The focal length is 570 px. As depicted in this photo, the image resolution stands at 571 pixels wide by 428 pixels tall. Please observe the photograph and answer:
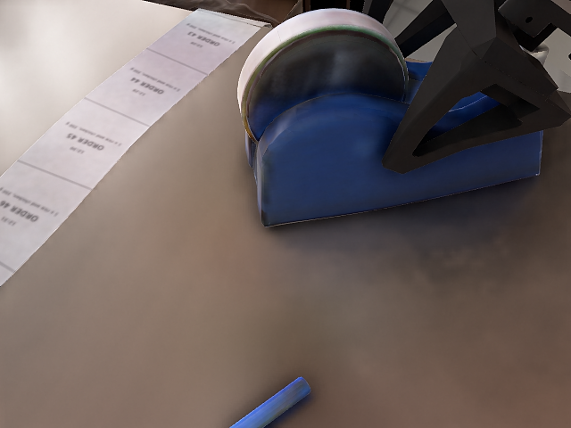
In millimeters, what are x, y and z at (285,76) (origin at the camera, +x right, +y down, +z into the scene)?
(0, -61, 255)

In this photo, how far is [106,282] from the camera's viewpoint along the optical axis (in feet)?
0.953

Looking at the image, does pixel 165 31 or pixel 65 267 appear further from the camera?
pixel 165 31

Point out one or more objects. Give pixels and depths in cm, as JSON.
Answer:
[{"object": "blue pen", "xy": [255, 422], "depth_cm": 23.7}, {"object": "white paper strip", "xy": [44, 206], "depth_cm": 32.2}]

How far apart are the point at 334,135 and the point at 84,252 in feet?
0.477

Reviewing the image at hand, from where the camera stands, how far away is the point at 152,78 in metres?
0.385

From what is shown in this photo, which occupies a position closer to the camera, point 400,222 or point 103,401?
point 103,401

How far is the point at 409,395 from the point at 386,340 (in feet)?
0.088

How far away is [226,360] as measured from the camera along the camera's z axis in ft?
0.857

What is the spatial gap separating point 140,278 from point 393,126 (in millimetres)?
147

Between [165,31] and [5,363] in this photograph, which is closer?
[5,363]

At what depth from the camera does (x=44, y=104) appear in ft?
1.235

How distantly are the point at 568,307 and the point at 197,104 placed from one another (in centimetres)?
24.3

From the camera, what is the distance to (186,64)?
1.287 ft

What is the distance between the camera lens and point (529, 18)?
206 millimetres

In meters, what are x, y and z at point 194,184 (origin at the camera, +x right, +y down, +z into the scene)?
(-0.052, -0.017, 0.327)

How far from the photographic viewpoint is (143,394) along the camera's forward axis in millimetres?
254

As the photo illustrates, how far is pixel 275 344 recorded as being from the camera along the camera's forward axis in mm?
265
